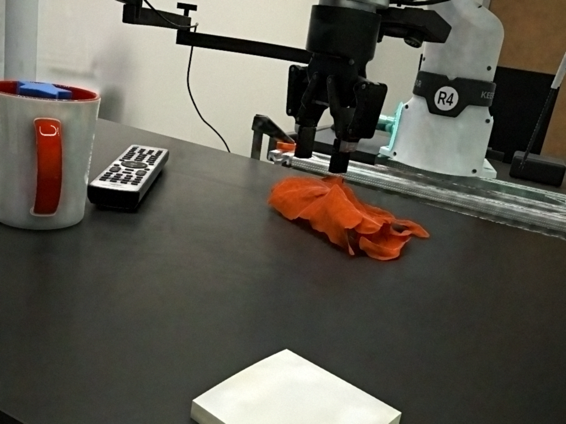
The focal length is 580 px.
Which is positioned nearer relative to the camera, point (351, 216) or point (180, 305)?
point (180, 305)

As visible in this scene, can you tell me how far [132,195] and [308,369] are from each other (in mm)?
297

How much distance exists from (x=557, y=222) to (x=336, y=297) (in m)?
0.493

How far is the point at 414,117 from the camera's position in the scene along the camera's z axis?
2.913 feet

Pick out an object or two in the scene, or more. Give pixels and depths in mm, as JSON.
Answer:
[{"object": "white remote control", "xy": [130, 187], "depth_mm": 561}, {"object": "orange cloth", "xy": [324, 201], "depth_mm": 571}]

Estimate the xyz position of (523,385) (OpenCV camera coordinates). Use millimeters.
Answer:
(152, 110, 364)

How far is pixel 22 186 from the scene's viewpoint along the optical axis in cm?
46.5

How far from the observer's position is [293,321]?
0.399 m

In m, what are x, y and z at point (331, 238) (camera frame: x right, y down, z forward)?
(0.046, 0.025, 0.548)

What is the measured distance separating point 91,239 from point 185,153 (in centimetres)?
37.1

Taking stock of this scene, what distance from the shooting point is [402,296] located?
467mm

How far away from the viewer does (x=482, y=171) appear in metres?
0.883

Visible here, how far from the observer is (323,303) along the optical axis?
17.00 inches

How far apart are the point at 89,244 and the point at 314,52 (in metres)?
0.305

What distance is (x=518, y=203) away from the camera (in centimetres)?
88.7

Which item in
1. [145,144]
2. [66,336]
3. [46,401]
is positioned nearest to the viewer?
[46,401]

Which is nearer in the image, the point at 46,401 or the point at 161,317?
the point at 46,401

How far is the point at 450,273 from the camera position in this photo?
534 millimetres
